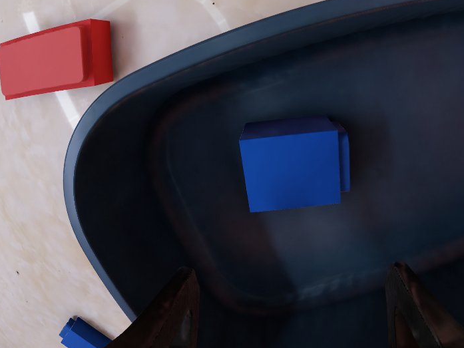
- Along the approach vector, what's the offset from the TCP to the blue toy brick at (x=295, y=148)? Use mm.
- 46 millimetres ahead.
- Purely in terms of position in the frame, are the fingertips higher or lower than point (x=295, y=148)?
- In the frame, the fingertips appear lower than point (x=295, y=148).
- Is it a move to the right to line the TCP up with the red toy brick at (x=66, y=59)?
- no
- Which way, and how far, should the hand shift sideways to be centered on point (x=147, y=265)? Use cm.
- 6.6 centimetres to the left.
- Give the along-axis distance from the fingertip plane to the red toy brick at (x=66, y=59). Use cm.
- That'd be 6.2 centimetres.
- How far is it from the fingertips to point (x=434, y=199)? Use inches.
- 4.4 inches from the fingertips.
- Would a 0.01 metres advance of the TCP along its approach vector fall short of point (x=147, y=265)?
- yes
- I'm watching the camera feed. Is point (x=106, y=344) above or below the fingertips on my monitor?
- In the shot, point (x=106, y=344) is below the fingertips.
